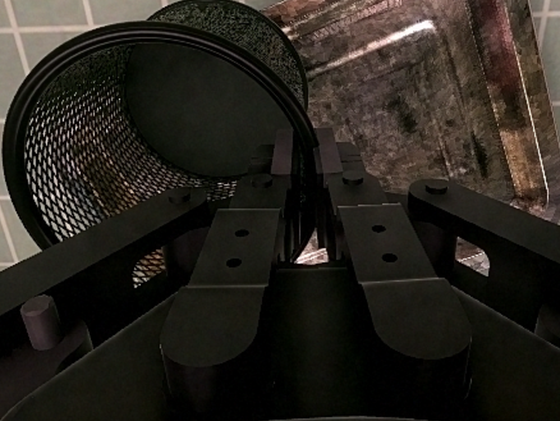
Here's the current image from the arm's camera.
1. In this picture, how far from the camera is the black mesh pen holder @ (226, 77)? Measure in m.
0.221 metres
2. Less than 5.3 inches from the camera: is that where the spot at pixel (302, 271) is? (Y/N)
Y
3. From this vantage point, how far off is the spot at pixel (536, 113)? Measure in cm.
25.5 centimetres
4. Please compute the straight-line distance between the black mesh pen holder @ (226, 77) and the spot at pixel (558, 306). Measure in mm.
171 millimetres
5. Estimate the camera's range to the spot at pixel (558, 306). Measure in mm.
86 millimetres
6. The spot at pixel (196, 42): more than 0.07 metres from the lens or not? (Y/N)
Y
